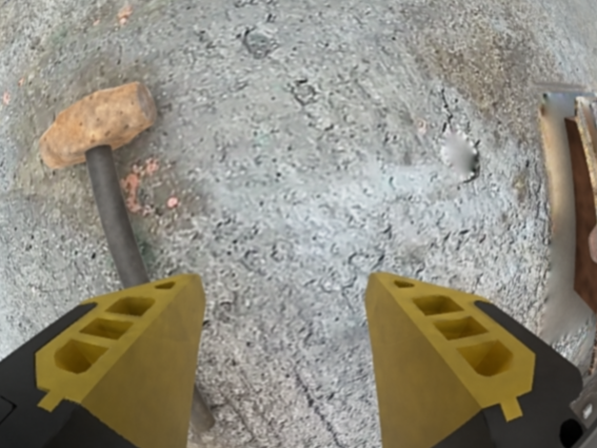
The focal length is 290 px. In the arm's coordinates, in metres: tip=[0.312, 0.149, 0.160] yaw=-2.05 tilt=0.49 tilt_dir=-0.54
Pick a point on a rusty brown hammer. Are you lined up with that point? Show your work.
Rusty brown hammer: at (85, 128)
Where the gripper would land: (282, 237)
Error right in the image ≈ -0.140 m
Error up in the image ≈ 0.084 m
Image right, in the arm's axes = (cos(yaw), sin(yaw)) = (cos(-2.05), sin(-2.05)) = (-0.461, -0.887)
Image up, in the arm's axes = (-sin(yaw), cos(yaw)) = (0.887, -0.461)
Move = error right * image right + error up * image up = -0.140 * (-0.461, -0.887) + 0.084 * (0.887, -0.461) = (0.139, 0.085) m
Goal = tip + move = (0.312, 0.149) + (0.139, 0.085) = (0.451, 0.234) m
Length of the move = sqrt(0.139^2 + 0.085^2) = 0.163 m
Lined up (within 0.02 m)? 0.163 >= 0.02, so no
